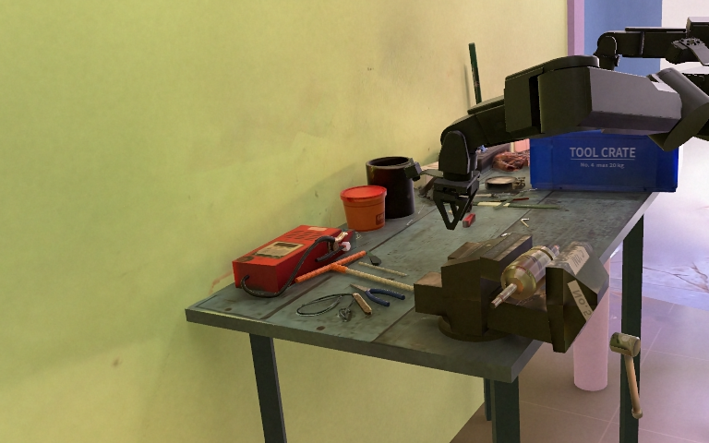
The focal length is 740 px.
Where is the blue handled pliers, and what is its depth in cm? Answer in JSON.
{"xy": [382, 292], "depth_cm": 144.7}
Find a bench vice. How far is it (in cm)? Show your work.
Location: (469, 289)
Opposite edges: (505, 336), (517, 233)
Span in pixels = √((517 - 505)² + (336 - 233)²) = 104 px
Real span ≈ 17.4 cm
Distance = focal length × real span / span in pixels = 740 × 17.4 / 104 = 123.8 cm
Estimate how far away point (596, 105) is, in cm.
106.7
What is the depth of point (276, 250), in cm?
158.2
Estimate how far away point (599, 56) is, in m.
1.99
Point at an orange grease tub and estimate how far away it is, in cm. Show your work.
Location: (354, 214)
Opposite edges: (345, 216), (384, 213)
Span in pixels = √((384 - 345)² + (216 - 213)²) = 39 px
Real span ≈ 10.0 cm
Distance = focal length × real span / span in pixels = 740 × 10.0 / 39 = 189.7 cm
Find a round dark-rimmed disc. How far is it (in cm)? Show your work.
Location: (507, 186)
Opposite edges: (484, 184), (525, 184)
Span in pixels = 525 - 484 = 41 px
Real span ≈ 11.1 cm
Distance = focal length × real span / span in pixels = 740 × 11.1 / 41 = 200.3 cm
